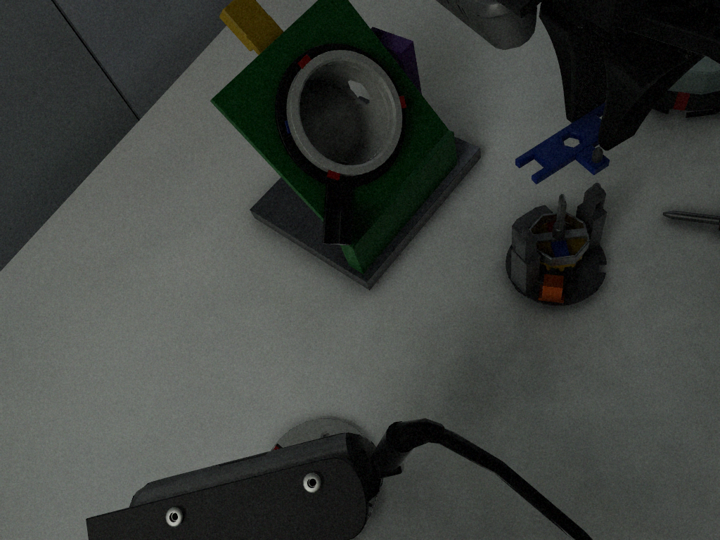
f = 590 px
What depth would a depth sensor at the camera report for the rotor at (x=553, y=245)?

37.7 cm.

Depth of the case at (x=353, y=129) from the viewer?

43.3 cm.

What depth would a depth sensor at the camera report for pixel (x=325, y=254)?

43.7 cm.

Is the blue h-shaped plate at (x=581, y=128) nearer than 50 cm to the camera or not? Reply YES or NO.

YES.

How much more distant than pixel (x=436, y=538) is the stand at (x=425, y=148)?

8.2 cm.

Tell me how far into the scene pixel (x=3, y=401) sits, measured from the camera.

44.7 cm.

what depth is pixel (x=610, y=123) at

29.4 cm.

